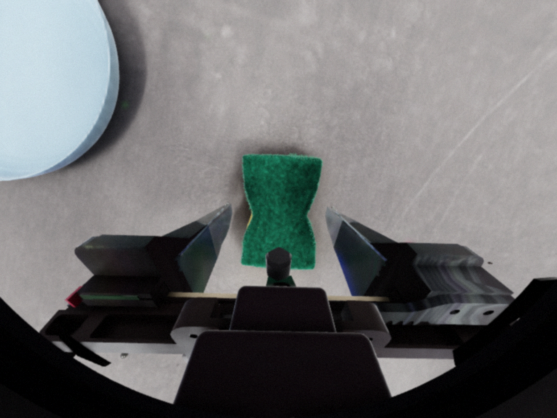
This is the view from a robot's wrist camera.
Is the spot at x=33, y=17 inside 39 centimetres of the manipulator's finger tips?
Yep
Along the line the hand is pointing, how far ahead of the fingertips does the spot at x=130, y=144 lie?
4.7 centimetres
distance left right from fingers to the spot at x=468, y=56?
Right: 18.0 centimetres
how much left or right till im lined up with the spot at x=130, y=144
Left: 14.5 centimetres
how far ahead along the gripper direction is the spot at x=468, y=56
9.2 centimetres
